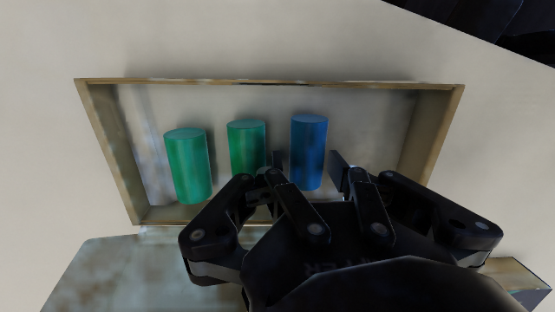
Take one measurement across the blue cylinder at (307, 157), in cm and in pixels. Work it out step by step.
Physical size ≈ 6.4 cm
Edges: (305, 190), (310, 114)
Apparent size = √((310 - 305)² + (190 - 114)²) = 76 px
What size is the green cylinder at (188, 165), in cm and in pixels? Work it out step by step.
Physical size ≈ 6.6 cm
Edges: (182, 127), (195, 203)
Apparent size = √((195 - 182)² + (203 - 127)²) = 77 px
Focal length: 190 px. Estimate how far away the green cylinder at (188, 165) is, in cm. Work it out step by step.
Distance from the camera = focal length · physical size / apparent size = 190 · 6.6 / 77 = 16.3 cm
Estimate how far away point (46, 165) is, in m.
0.195
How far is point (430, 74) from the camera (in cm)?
16.9
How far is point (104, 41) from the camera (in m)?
0.152
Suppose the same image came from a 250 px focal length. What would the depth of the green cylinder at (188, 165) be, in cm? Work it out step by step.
Distance from the camera = focal length · physical size / apparent size = 250 · 6.6 / 77 = 21.4 cm
